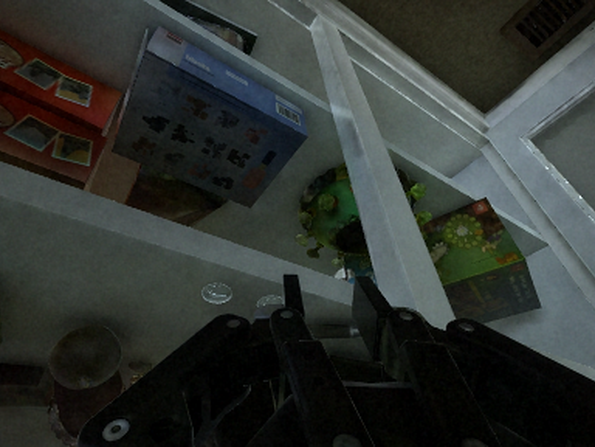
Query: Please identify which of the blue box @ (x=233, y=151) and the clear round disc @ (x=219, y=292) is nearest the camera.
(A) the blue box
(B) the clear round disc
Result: (B)
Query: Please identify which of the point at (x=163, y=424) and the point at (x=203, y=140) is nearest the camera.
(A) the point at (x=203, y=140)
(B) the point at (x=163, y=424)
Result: (B)
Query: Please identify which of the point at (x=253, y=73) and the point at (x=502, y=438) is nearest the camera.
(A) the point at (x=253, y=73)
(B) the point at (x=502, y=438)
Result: (B)
